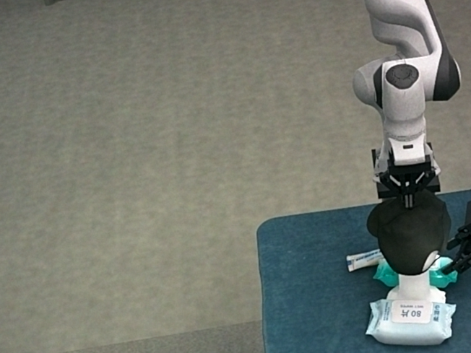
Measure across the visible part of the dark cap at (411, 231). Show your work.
Physical size ≈ 18.5 cm
Edge pixels: (380, 250), (447, 211)
Apparent size = sqrt((447 - 380)^2 + (250 - 211)^2) = 78 px
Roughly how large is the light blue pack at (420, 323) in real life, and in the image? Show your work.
Physical size ≈ 19.0 cm
Edge pixels: (369, 320), (450, 325)
Apparent size = sqrt((450 - 369)^2 + (325 - 320)^2) = 81 px
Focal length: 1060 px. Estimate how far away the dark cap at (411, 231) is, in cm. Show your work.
Distance = focal length * physical size / apparent size = 1060 * 18.5 / 78 = 251.4 cm
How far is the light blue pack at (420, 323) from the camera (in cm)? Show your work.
Distance = focal length * physical size / apparent size = 1060 * 19.0 / 81 = 248.6 cm
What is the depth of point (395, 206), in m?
2.430
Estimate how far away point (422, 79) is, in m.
2.245
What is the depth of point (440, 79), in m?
2.238
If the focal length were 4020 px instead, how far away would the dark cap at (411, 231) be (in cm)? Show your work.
Distance = focal length * physical size / apparent size = 4020 * 18.5 / 78 = 953.5 cm
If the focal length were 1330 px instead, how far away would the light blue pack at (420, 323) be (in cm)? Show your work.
Distance = focal length * physical size / apparent size = 1330 * 19.0 / 81 = 312.0 cm
